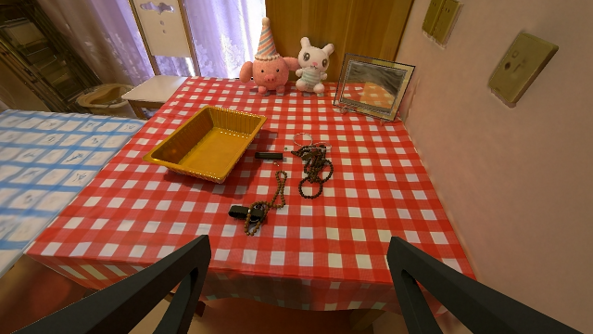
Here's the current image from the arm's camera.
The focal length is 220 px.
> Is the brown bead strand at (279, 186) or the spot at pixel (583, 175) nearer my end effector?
spot at pixel (583, 175)
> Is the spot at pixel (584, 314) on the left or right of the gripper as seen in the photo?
right
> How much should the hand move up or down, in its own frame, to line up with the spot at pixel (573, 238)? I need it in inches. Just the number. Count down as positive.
+4.0
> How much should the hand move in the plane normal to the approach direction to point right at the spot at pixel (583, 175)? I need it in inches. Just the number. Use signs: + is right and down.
(+12.7, +1.2)
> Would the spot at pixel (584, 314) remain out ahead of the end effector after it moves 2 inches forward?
Yes
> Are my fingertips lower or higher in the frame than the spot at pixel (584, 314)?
Higher
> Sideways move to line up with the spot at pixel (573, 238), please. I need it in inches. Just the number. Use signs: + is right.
+12.6
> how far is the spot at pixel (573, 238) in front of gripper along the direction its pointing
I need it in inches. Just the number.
4.6
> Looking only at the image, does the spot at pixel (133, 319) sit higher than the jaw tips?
No
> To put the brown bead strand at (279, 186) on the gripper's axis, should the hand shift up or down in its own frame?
down
